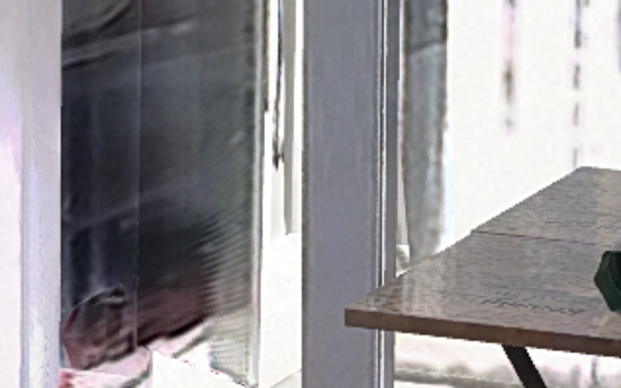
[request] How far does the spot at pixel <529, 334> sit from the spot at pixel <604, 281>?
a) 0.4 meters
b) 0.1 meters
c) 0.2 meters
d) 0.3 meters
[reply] b
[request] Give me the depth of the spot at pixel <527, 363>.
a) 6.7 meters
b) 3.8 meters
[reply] b
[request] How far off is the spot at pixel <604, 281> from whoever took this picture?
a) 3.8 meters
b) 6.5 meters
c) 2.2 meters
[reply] a
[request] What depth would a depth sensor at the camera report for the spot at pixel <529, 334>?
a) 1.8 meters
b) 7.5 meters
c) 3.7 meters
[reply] c
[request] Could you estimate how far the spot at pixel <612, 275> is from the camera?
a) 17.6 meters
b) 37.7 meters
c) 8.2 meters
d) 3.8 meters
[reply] d
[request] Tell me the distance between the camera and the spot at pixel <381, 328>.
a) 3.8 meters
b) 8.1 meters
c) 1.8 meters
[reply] a
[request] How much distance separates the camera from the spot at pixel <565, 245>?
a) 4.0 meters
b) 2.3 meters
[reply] a
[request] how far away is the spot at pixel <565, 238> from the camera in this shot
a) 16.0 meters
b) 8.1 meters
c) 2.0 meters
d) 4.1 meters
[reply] d
